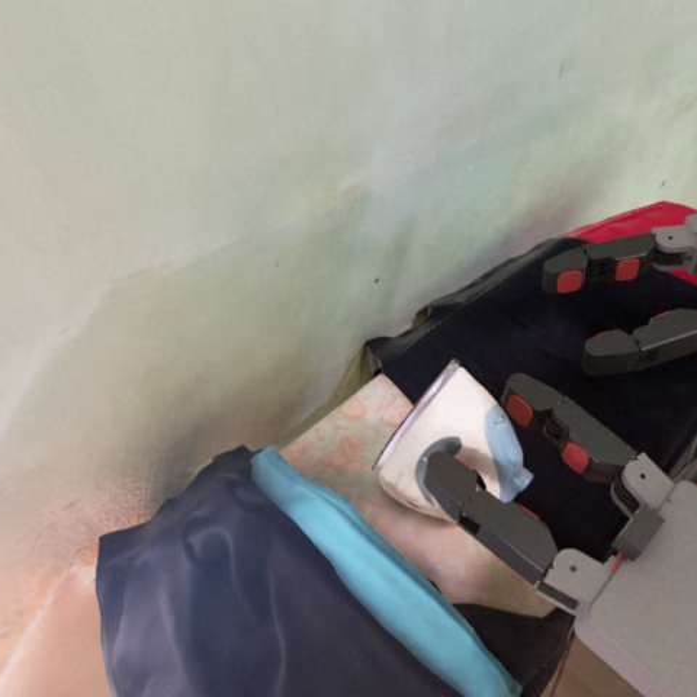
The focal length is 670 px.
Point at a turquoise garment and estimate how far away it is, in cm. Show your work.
Position in the image: (462, 667)
Edge pixels: (360, 602), (405, 557)
Size in the image = sqrt((405 - 360)^2 + (602 - 557)^2) = 64 px
Real size ≈ 6.5 cm
Depth = focal length * real size / size in the image = 670 * 6.5 / 64 = 68.0 cm
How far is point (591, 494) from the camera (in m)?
0.810
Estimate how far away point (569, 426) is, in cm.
66.2
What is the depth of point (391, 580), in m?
0.682
